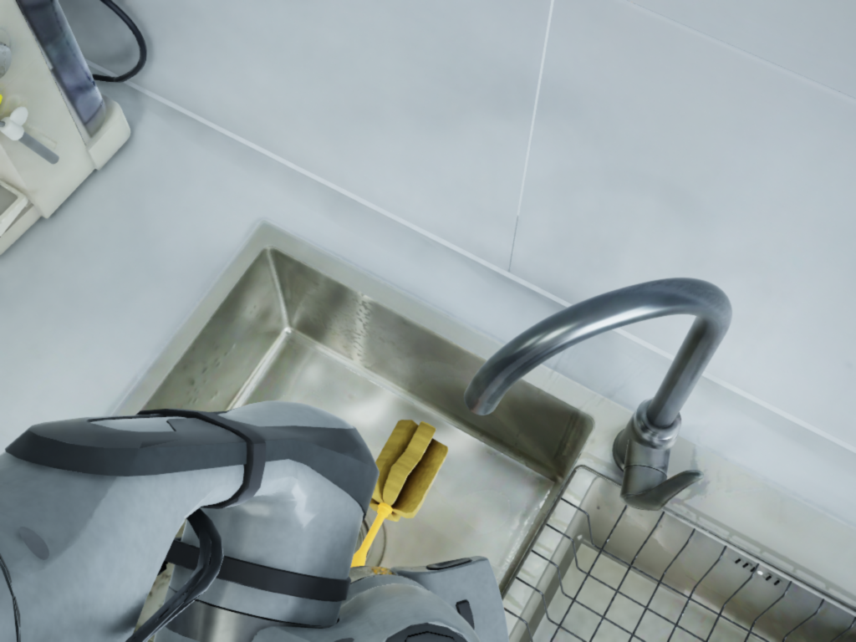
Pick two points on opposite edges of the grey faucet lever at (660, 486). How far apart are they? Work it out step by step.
Real span ≈ 3.1 cm
Opposite edges: (659, 509), (662, 473)
Span in the image = √((662 - 659)² + (509 - 473)²) = 36 px
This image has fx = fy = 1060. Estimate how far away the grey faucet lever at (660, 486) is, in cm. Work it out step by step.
Distance = focal length × real span / span in the image = 1060 × 3.1 / 36 = 91.3 cm
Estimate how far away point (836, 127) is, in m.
0.676
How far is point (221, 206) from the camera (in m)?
1.093
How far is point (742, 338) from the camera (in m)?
0.931
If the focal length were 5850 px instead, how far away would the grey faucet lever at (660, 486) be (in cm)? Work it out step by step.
Distance = focal length × real span / span in the image = 5850 × 3.1 / 36 = 503.8 cm
